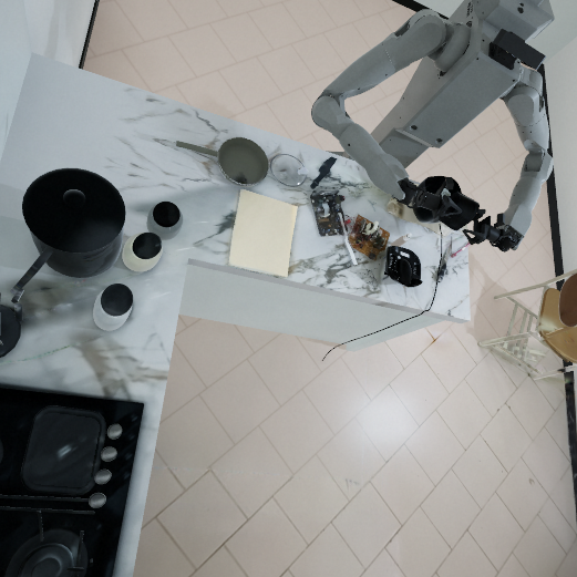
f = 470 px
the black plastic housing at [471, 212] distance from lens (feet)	5.6
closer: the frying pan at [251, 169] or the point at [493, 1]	point at [493, 1]
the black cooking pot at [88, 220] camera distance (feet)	4.2
